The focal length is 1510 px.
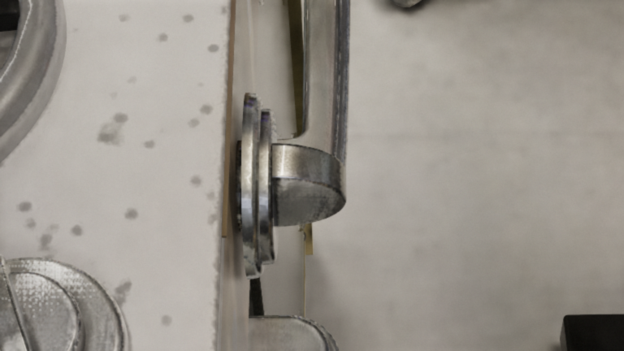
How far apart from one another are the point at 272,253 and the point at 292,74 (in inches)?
18.63

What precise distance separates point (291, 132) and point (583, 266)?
28.4cm

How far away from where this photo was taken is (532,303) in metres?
1.030

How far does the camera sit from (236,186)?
0.446m

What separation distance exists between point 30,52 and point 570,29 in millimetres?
830

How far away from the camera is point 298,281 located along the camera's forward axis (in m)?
0.919

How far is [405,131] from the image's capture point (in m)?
1.129

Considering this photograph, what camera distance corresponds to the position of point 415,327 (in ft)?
3.353

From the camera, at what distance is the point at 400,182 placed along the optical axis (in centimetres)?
109.9

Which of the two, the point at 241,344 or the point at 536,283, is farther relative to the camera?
the point at 536,283

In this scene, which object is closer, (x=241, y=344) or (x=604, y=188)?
(x=241, y=344)

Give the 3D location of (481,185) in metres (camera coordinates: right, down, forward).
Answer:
(0.123, 0.007, 1.094)

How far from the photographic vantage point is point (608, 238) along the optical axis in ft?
3.481

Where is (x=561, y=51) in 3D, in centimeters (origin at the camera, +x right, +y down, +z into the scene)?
(19.4, -9.6, 117.2)

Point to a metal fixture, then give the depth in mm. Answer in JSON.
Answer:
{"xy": [285, 173], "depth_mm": 438}

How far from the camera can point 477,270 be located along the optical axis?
104.9 centimetres

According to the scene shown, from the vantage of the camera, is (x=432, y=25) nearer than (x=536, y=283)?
No

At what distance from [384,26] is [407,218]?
190mm
